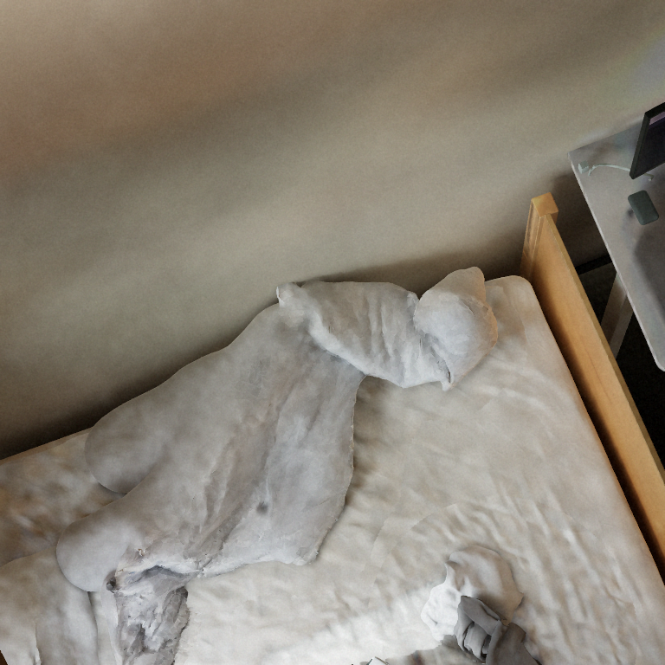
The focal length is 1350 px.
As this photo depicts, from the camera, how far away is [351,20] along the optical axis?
9.437 ft

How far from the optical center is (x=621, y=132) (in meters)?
3.94

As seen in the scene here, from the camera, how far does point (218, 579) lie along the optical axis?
4074 millimetres

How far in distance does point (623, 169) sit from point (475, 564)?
1.23 metres

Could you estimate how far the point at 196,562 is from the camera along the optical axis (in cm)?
395.9

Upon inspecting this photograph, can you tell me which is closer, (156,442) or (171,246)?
(171,246)

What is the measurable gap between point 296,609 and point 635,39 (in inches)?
74.92

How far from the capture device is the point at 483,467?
4.12 meters

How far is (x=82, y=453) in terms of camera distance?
166.81 inches

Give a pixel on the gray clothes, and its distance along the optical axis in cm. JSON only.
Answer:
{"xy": [493, 642], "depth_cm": 385.4}

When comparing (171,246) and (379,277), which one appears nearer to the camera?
(171,246)

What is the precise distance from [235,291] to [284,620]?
0.99 metres

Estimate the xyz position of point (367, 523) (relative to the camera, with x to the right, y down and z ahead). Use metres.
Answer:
(0.106, 0.580, 4.088)

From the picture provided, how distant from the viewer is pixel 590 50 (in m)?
3.41

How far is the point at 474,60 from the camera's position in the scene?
10.604 feet

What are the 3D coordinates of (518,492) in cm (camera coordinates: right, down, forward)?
(56.3, 48.4, 408.1)

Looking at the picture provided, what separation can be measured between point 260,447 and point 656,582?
1.23 m

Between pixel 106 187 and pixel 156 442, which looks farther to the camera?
pixel 156 442

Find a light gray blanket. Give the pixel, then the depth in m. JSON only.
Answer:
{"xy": [245, 494], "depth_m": 4.008}
